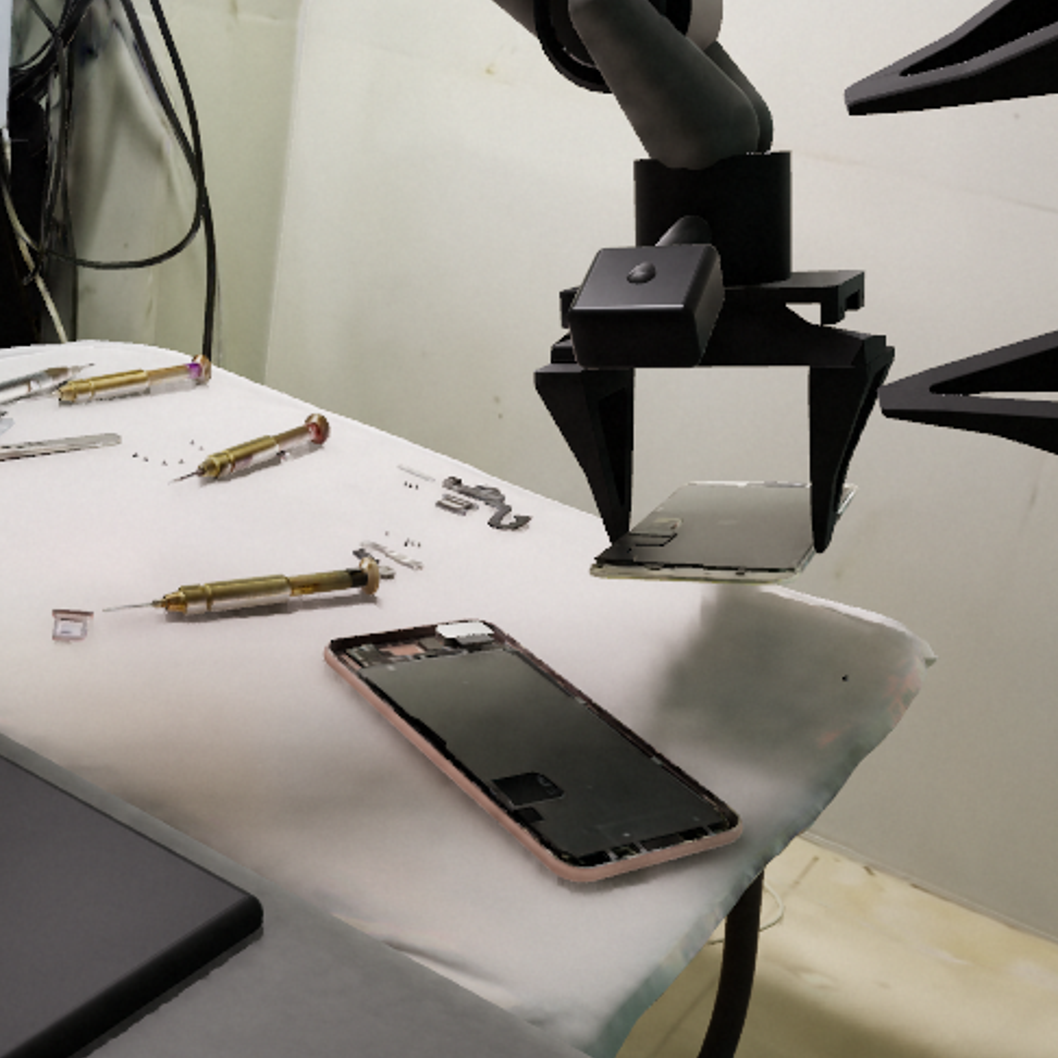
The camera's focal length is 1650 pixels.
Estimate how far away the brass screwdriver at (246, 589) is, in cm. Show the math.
Real span ≈ 9.3 cm
Opposite edges: (154, 600), (378, 574)
Apparent span = sqrt((378 - 154)^2 + (600 - 574)^2) = 226 px
Depth = focal length * real span / apparent span = 1650 * 9.3 / 226 = 67.9 cm
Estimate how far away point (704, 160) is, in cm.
57.1
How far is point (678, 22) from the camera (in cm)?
56.6
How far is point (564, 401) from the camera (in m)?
0.613
